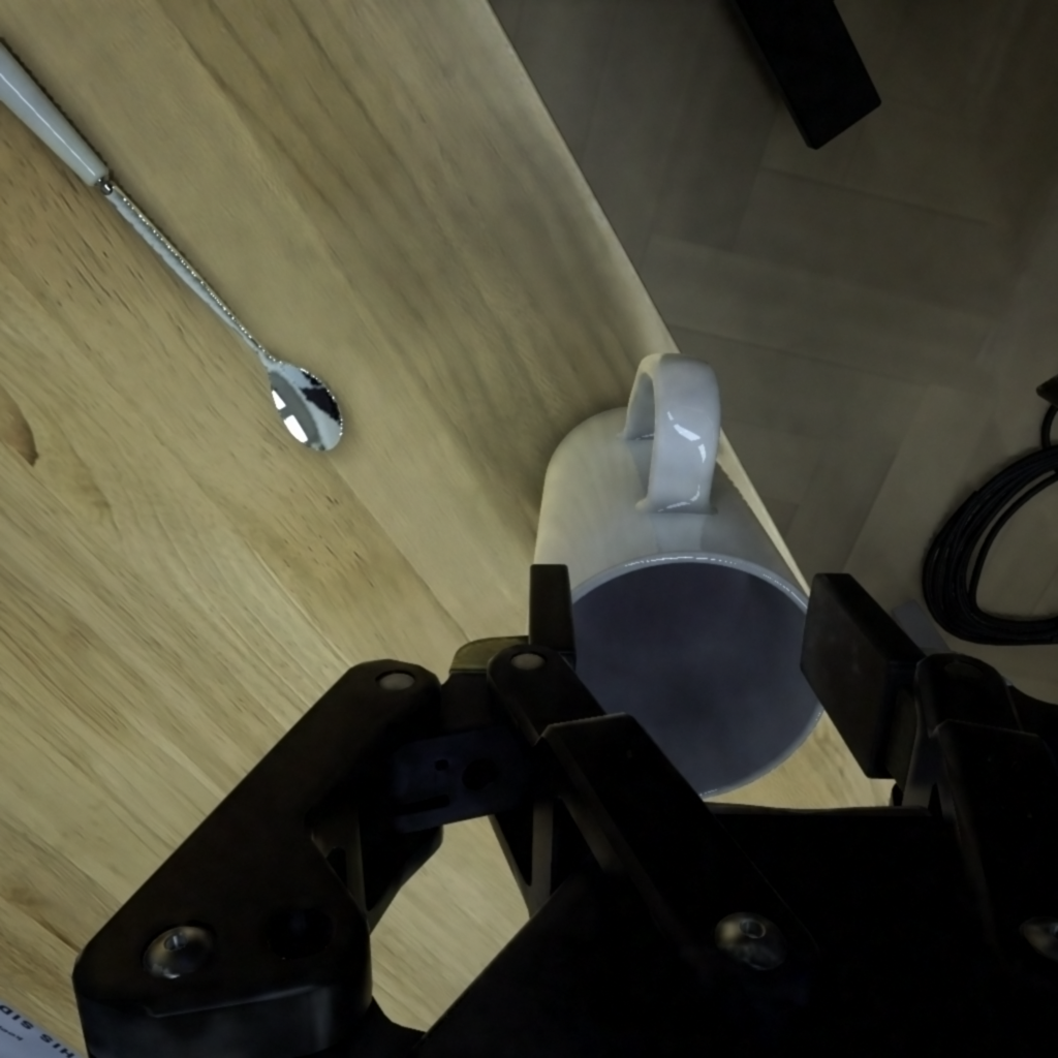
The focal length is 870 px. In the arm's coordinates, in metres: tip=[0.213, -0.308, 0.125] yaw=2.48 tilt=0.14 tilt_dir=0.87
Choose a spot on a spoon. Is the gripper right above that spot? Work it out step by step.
Spoon: pixel (313, 404)
Where the gripper would land: (614, 355)
Offset right in the picture ≈ -0.113 m
Offset up in the picture ≈ -0.019 m
Picture right, in the arm's axes = (cos(yaw), sin(yaw)) = (cos(2.48), sin(2.48)) = (-0.789, 0.614)
Picture up, in the arm's axes = (-sin(yaw), cos(yaw)) = (-0.614, -0.789)
Move = offset right × picture right + offset up × picture up = -0.113 × (-0.789, 0.614) + (-0.019) × (-0.614, -0.789) = (0.101, -0.054) m
Goal = tip + move = (0.213, -0.308) + (0.101, -0.054) = (0.314, -0.362) m
Length of the move = √(0.101² + (-0.054)²) = 0.115 m
Lined up (within 0.02 m)? 0.115 ≥ 0.02, so no
